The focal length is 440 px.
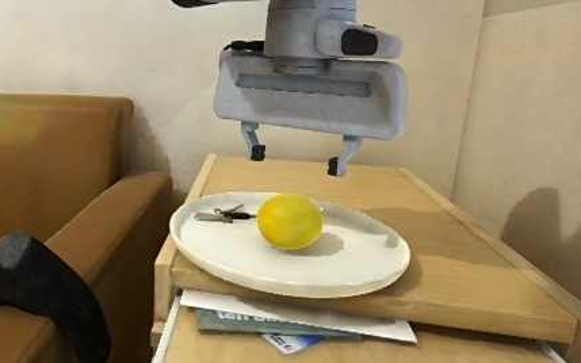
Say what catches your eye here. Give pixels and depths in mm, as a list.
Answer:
- yellow lemon [299, 229]: 503 mm
- grey-green flat rectangle [229, 323]: 435 mm

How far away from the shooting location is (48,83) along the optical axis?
0.917 metres

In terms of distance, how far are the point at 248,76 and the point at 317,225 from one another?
182 millimetres

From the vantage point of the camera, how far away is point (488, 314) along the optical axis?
19.37 inches

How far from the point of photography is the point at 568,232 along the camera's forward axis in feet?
2.373

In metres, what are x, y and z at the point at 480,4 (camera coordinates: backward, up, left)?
(-0.973, 0.341, -0.314)

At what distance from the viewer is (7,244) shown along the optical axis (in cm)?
39.5

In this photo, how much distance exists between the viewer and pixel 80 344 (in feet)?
1.301

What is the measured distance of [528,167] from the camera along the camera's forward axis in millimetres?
812

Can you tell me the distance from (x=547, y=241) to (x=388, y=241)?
11.04 inches

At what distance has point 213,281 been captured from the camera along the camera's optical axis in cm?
46.4

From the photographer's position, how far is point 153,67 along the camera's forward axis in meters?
0.935

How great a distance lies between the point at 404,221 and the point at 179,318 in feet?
1.224

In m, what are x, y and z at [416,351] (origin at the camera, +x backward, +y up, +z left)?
(-0.468, -0.151, -0.093)
